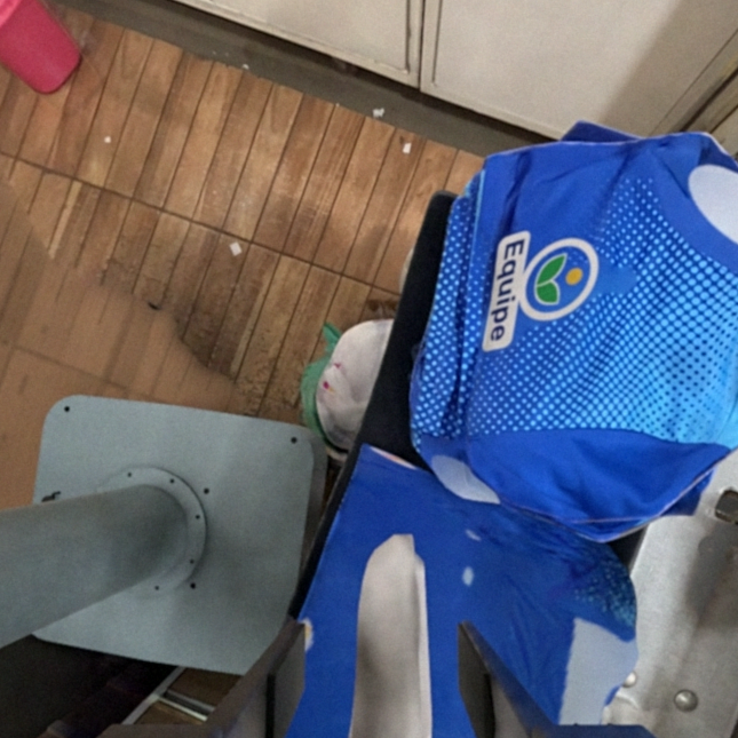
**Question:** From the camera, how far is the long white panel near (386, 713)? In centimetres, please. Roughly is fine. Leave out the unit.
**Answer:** 14

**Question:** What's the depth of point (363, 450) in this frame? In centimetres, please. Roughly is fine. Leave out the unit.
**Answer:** 38

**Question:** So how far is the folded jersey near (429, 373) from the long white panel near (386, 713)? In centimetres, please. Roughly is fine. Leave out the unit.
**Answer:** 24

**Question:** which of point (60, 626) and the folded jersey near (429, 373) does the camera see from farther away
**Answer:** point (60, 626)

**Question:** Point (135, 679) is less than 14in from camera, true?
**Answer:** no

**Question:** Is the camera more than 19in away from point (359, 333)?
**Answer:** yes

